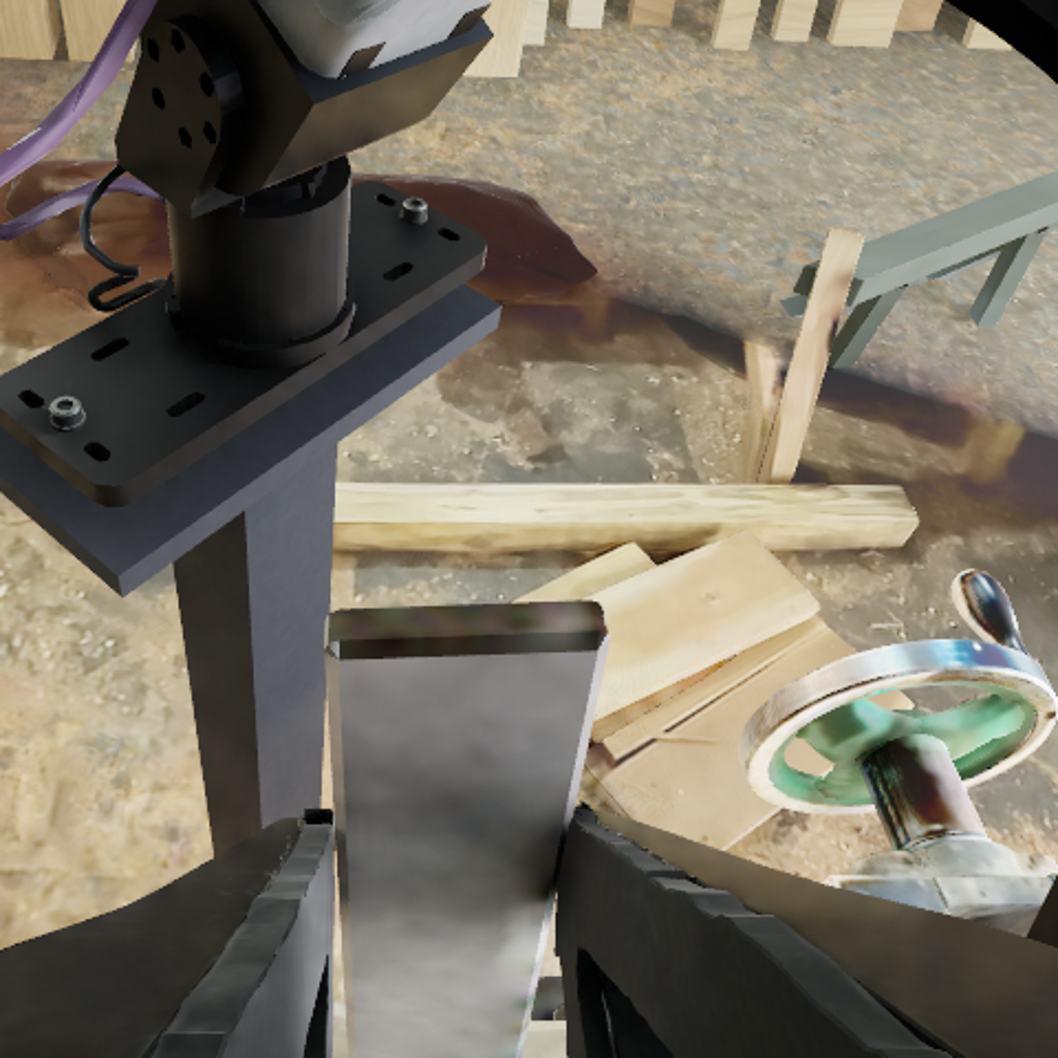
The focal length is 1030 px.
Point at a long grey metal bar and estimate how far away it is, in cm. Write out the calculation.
Pixel: (435, 887)
Opposite edges: (335, 836), (568, 827)
Size in pixels = sqrt((568 - 335)^2 + (836 - 827)^2) = 233 px
Actual size ≈ 2.0 cm
Distance = focal length * actual size / size in pixels = 1030 * 2.0 / 233 = 8.8 cm
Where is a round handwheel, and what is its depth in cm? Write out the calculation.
Pixel: (1003, 728)
Opposite edges: (776, 804), (1024, 645)
Size in pixels = sqrt((1024 - 776)^2 + (804 - 645)^2) = 295 px
Actual size ≈ 17.6 cm
Distance = focal length * actual size / size in pixels = 1030 * 17.6 / 295 = 61.5 cm
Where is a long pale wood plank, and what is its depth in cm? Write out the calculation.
Pixel: (867, 510)
Opposite edges: (625, 485), (625, 544)
Size in pixels = 544 - 485 = 59 px
Actual size ≈ 9.1 cm
Distance = focal length * actual size / size in pixels = 1030 * 9.1 / 59 = 158.9 cm
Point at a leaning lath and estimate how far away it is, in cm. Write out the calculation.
Pixel: (807, 347)
Opposite edges: (773, 484), (847, 231)
Size in pixels = sqrt((847 - 773)^2 + (484 - 231)^2) = 264 px
Actual size ≈ 38.9 cm
Distance = focal length * actual size / size in pixels = 1030 * 38.9 / 264 = 151.8 cm
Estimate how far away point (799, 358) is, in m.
1.575
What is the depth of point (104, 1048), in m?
0.038
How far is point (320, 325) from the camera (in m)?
0.366
